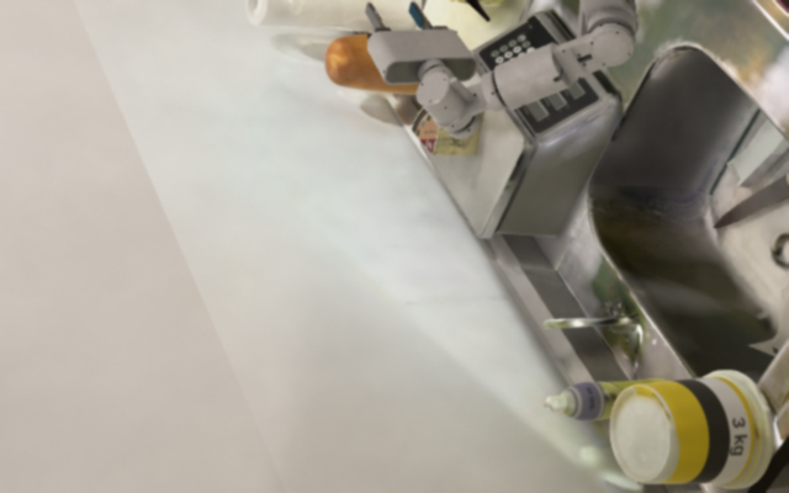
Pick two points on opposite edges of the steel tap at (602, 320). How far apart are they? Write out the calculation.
Physical size ~ 15.5 cm
Endpoints: (543, 324), (639, 318)
Apparent size = sqrt((639 - 543)**2 + (324 - 318)**2) = 96 px
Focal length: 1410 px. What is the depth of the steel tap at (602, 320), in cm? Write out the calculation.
Distance = focal length * physical size / apparent size = 1410 * 15.5 / 96 = 227.7 cm
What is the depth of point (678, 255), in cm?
256.7
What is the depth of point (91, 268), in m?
2.275
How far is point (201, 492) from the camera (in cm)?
199.7
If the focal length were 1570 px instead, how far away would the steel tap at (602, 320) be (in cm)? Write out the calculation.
Distance = focal length * physical size / apparent size = 1570 * 15.5 / 96 = 253.5 cm
